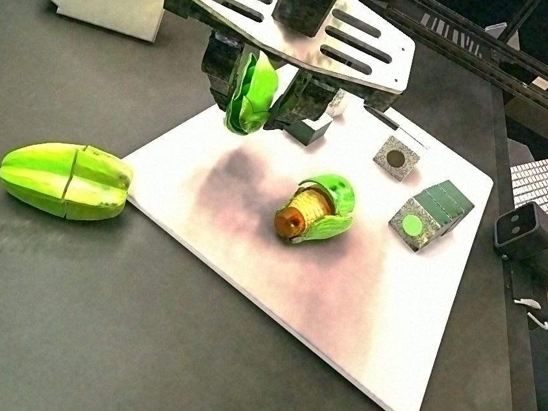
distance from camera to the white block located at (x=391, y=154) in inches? 18.7 inches
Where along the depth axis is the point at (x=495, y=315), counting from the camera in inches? 16.6 inches
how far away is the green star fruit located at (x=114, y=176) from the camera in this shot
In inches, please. 11.8 inches
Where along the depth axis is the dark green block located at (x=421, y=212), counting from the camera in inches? 16.0 inches
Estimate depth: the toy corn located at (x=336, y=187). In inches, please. 14.2 inches
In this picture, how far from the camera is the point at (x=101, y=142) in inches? 14.6 inches
